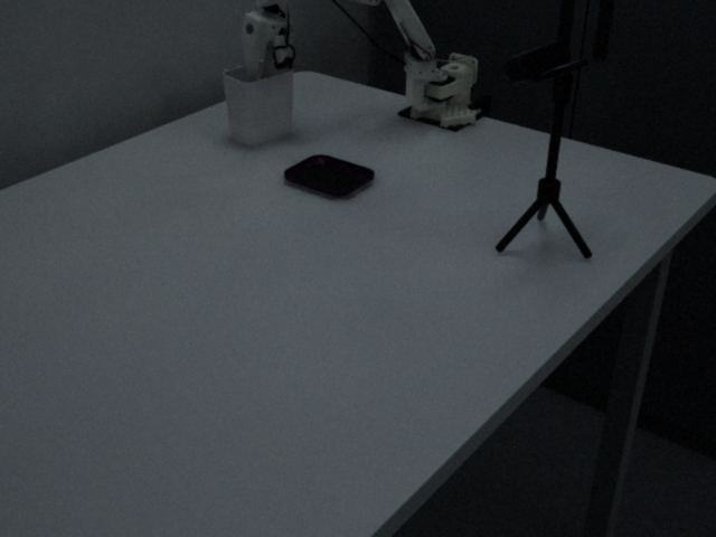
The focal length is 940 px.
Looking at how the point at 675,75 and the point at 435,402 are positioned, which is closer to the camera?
the point at 435,402

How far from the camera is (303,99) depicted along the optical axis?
1.54 m

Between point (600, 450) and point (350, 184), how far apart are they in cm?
62.1

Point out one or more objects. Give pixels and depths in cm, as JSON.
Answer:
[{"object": "shallow rectangular container", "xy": [338, 177], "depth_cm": 128.3}]

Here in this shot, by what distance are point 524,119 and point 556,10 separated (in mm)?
214

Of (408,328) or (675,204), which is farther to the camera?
(675,204)

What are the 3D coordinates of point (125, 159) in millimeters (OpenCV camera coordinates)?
(-329, -155, 1334)

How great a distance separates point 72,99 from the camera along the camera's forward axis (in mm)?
1372

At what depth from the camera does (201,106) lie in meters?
1.59

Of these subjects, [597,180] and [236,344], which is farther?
[597,180]

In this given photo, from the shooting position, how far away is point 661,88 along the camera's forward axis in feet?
5.15

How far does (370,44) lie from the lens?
1930mm

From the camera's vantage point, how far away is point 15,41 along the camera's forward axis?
126.6cm

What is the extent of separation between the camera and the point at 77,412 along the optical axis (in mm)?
859

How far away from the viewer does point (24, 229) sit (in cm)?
115.3

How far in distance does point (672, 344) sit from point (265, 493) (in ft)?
3.90

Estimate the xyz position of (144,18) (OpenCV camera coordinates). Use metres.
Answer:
(-0.325, -0.381, 1.433)

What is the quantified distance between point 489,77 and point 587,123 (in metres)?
0.21
